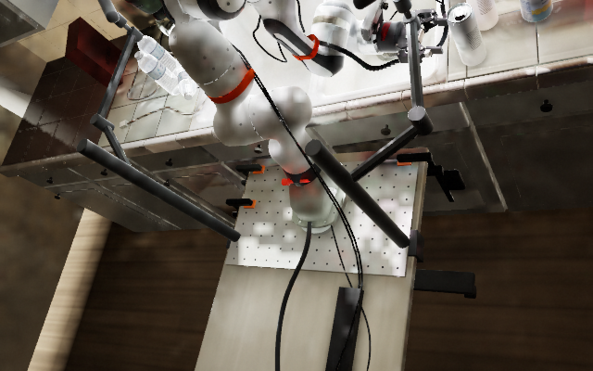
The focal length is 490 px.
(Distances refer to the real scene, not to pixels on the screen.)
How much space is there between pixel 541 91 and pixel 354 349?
0.76m

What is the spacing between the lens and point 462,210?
1.83m

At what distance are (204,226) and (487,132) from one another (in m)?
1.55

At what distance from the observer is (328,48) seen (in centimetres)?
119.2

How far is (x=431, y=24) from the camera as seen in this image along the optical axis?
119.0 cm

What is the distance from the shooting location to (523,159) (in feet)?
4.72

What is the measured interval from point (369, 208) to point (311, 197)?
0.29m

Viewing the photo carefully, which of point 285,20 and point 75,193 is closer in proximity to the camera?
point 285,20

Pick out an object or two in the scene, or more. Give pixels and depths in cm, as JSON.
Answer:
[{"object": "dark red box", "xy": [85, 41], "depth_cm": 185.8}, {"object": "water bottle", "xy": [168, 83], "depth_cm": 168.5}]

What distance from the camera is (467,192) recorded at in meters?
1.69

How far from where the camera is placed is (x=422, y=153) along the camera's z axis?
1313mm

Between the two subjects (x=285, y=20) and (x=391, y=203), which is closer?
(x=285, y=20)

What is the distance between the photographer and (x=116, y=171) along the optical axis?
1158mm

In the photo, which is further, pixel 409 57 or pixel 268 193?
pixel 268 193

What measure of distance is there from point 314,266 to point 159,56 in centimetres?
92.0

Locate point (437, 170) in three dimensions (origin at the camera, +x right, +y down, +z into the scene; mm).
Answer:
(390, -42, 1357)

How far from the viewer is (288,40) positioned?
1.12m

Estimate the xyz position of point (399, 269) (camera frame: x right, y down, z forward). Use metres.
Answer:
(0.259, 0.210, 1.232)
